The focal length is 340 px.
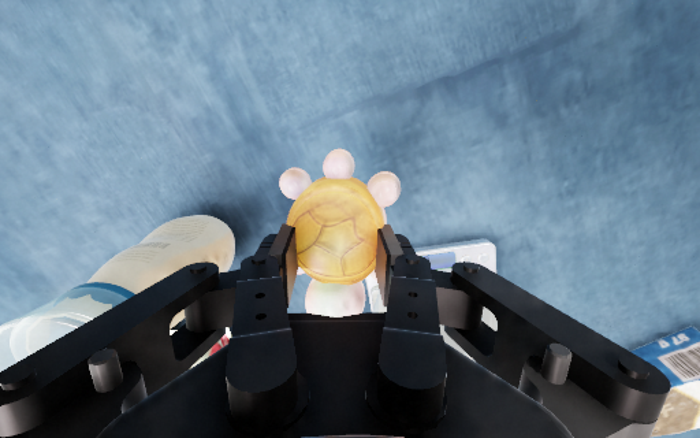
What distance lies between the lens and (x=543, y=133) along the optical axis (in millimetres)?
239

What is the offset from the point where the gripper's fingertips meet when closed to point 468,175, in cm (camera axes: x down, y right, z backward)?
(-4.6, 9.5, -9.8)

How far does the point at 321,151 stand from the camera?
0.826 ft

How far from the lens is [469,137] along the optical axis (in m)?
0.243

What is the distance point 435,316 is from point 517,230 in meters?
0.220

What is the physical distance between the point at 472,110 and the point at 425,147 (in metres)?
0.040

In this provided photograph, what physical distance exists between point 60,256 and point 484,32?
0.383 meters

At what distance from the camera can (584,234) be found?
10.41 inches

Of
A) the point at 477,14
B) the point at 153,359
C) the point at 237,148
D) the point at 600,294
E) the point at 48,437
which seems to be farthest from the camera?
the point at 600,294

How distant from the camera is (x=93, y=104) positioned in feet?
0.815

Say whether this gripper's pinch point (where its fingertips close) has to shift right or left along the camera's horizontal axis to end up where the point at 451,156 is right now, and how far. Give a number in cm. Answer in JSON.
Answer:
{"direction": "right", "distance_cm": 8.1}

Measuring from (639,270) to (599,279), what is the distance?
30mm

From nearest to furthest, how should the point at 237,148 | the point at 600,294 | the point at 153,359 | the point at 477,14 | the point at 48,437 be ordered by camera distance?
the point at 48,437, the point at 153,359, the point at 477,14, the point at 237,148, the point at 600,294

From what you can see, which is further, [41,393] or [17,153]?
[17,153]

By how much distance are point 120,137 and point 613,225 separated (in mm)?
383

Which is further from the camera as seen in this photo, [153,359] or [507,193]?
[507,193]

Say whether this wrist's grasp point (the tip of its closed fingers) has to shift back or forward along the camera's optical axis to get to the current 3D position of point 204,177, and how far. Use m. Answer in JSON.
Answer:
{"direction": "forward", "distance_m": 0.109}

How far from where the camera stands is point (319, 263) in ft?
0.492

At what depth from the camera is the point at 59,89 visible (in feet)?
0.806

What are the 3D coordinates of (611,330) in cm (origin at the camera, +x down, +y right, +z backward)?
(9.7, 22.9, -29.4)

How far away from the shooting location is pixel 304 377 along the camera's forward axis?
0.067m

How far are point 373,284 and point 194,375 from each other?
0.216 metres

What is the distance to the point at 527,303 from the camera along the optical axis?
0.303ft

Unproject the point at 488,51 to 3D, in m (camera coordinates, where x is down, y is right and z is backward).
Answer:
(-0.111, 0.092, -0.222)

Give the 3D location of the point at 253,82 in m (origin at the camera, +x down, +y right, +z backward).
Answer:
(-0.096, -0.068, -0.237)

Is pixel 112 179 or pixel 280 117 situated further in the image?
pixel 112 179

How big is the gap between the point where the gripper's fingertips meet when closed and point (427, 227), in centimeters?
13.3
